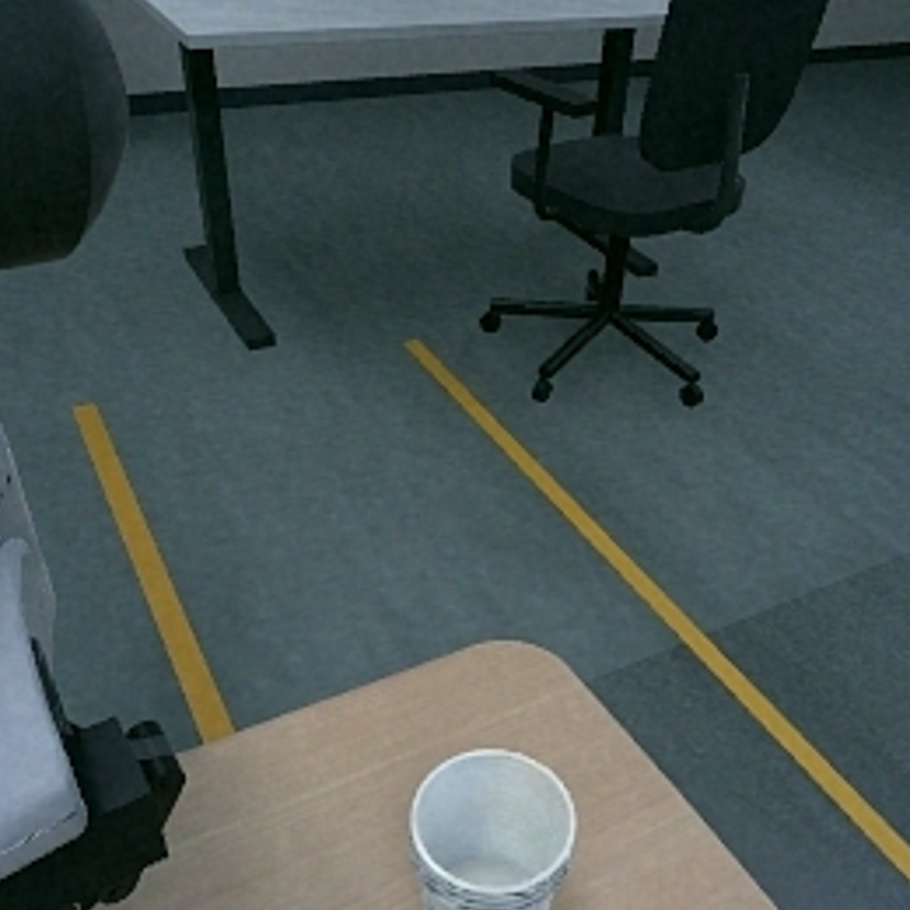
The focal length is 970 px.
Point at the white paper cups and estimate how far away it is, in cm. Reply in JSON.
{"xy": [474, 838], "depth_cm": 48.8}
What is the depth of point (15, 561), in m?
0.212
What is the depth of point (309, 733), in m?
0.583
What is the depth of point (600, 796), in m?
0.562
